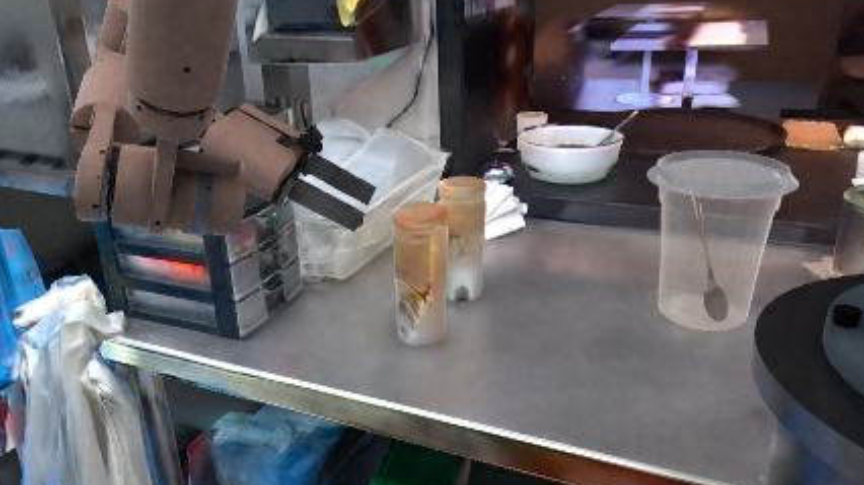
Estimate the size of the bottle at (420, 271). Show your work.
Real span ~ 18.0 cm
Edge pixels: (420, 201), (420, 347)
Span in the image = 347 - 201 = 146 px
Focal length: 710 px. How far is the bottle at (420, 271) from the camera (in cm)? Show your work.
Depth = focal length * real span / span in the image = 710 * 18.0 / 146 = 87.5 cm
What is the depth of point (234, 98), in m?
1.289
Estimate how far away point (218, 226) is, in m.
0.620
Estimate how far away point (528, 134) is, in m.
1.384
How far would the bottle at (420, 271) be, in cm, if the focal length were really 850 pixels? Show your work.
Depth = focal length * real span / span in the image = 850 * 18.0 / 146 = 104.8 cm
